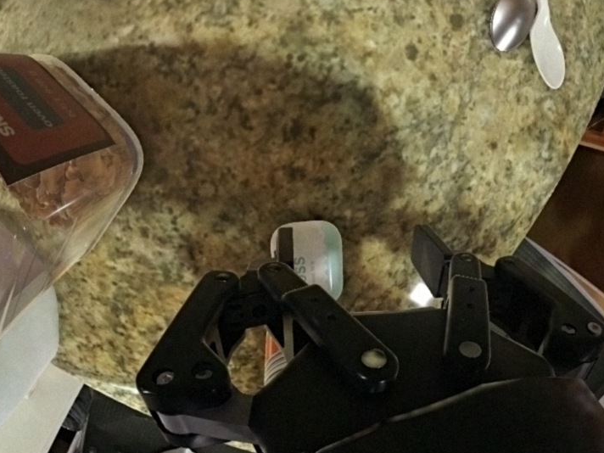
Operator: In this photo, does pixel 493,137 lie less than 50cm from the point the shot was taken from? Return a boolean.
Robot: true
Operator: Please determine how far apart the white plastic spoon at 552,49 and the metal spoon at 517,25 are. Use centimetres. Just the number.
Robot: 4.3
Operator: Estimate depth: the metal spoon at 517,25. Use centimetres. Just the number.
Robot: 15.7
